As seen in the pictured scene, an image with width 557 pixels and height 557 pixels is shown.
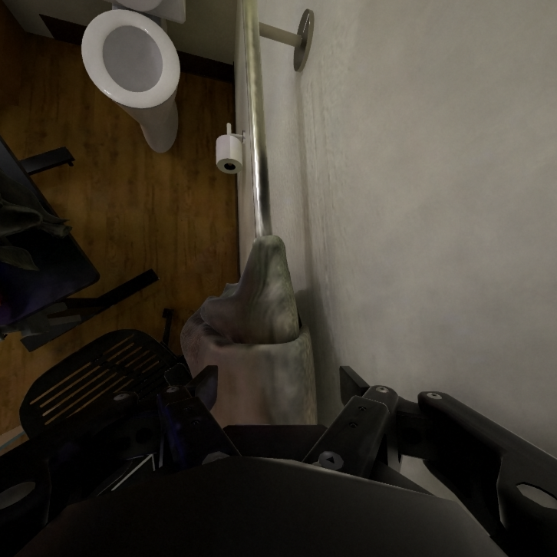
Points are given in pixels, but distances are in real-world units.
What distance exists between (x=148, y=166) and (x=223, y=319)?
4.688 feet

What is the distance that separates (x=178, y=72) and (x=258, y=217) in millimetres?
1219

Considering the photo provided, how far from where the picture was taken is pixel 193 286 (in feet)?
4.07

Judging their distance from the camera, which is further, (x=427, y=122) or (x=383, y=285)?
(x=383, y=285)

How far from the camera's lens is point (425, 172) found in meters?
0.11

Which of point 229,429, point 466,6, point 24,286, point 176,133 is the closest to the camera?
point 229,429

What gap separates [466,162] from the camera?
95mm

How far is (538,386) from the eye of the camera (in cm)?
7.7

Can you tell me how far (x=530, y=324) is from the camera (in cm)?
7.8

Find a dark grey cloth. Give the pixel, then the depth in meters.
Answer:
[2,215], 0.342 meters

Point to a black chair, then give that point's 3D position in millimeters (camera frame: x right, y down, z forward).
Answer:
(173, 373), at (-267, 240, 535)

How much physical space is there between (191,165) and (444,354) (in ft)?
5.11

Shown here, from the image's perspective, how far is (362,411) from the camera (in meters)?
0.07

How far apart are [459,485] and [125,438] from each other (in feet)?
0.40

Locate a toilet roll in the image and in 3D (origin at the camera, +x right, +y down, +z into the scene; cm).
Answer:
[228,146], at (-19.8, -53.4, 80.5)

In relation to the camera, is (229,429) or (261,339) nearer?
(229,429)

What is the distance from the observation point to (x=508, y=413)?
0.09 metres

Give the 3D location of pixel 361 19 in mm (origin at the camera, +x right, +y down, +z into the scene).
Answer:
(68, -212, 158)

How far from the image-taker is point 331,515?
0.01 m

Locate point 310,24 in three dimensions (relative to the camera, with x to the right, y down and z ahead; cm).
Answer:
(3.9, -30.6, 23.5)
